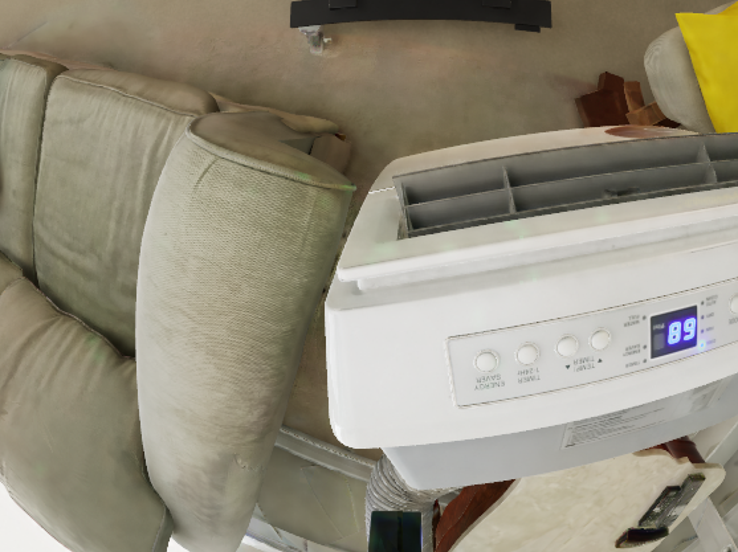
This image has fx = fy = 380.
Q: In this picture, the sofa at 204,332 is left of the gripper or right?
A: left
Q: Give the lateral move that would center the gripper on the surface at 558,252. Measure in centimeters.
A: 10.1 centimeters right
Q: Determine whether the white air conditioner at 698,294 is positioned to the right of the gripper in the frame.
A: yes
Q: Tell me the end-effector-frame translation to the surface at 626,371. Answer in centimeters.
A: 14.7 centimeters right; 2.8 centimeters down; 13.3 centimeters forward
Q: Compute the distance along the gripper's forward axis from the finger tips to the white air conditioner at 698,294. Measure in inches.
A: 5.1 inches
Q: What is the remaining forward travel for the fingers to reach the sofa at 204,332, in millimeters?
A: 303 millimeters
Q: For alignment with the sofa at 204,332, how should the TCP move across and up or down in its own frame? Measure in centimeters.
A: 21.8 centimeters left; 6.7 centimeters down
